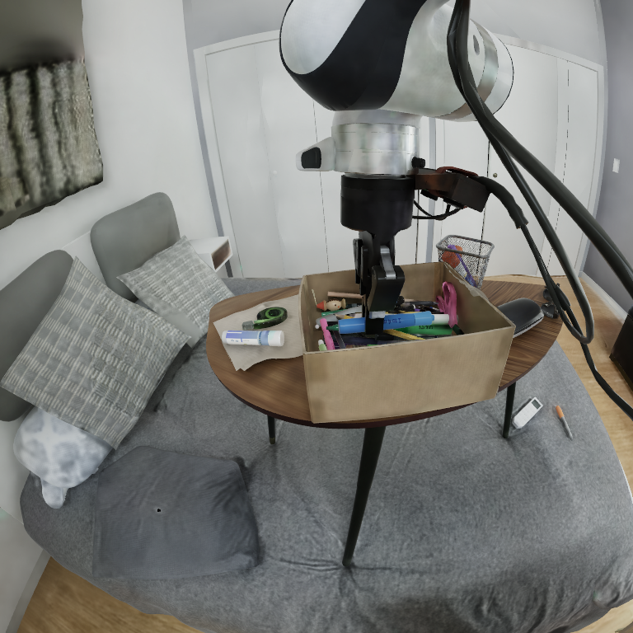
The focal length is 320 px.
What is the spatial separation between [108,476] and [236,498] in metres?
0.43

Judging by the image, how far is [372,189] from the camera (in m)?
0.27

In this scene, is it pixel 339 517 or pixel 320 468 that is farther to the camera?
pixel 320 468

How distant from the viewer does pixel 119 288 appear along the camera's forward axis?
1.23 meters

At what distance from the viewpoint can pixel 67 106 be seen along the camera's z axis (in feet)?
2.93

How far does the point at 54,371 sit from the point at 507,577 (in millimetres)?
1235

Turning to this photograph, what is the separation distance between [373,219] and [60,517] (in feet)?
3.79

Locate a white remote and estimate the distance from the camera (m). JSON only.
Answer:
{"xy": [520, 416], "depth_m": 0.823}

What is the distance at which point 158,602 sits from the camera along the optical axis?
0.54 m

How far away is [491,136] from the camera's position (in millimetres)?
95

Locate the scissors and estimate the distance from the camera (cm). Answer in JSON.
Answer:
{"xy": [452, 300], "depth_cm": 43.5}

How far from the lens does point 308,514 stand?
671 mm

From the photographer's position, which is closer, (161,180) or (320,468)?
(320,468)

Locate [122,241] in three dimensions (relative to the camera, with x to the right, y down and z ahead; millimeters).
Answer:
(-851, -327, 1198)

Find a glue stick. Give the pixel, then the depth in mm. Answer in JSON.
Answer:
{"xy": [242, 336], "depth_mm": 496}

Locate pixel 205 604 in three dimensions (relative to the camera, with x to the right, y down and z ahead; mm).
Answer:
(-259, 673, 498)

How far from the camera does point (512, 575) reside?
452 millimetres

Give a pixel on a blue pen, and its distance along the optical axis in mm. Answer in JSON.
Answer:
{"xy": [400, 321], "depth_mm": 373}

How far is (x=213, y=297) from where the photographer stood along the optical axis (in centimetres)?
135.8

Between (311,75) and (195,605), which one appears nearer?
(311,75)

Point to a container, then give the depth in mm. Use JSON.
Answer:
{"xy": [470, 255], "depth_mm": 487}

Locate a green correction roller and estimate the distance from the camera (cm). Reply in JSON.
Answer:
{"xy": [278, 315], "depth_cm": 56.1}

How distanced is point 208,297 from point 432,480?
1105 millimetres
